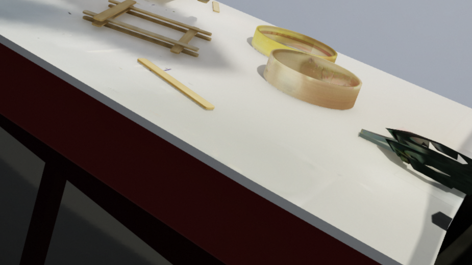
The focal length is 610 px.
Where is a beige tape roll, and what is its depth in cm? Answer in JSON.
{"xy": [318, 89], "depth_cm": 52.8}
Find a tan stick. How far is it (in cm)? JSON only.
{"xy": [148, 63], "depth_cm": 48.9}
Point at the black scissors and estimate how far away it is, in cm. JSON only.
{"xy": [462, 180], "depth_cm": 44.0}
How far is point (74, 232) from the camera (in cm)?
141.6
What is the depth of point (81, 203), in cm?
153.5
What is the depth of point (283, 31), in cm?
71.6
